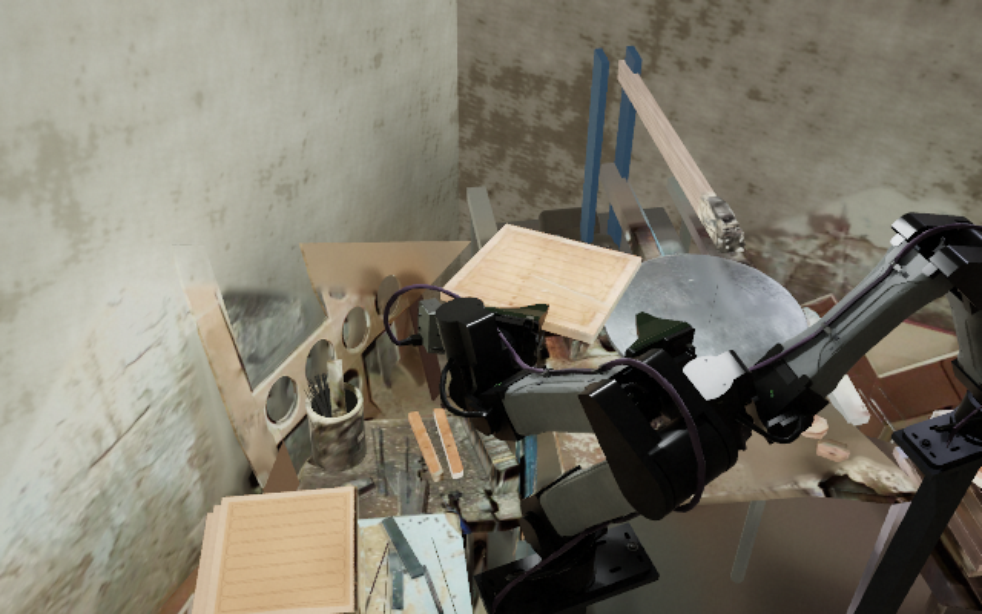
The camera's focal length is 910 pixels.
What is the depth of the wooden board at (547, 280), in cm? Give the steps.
Real size ~ 22.2 cm
Endpoints: (471, 258), (618, 301)
Apparent size = sqrt((618 - 471)**2 + (301 - 258)**2) = 153 px
Distance from the camera = focal length * real size / apparent size = 910 * 22.2 / 153 = 132.0 cm
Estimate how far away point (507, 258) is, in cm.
132.1
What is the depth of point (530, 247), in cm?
135.5
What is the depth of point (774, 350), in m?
1.030
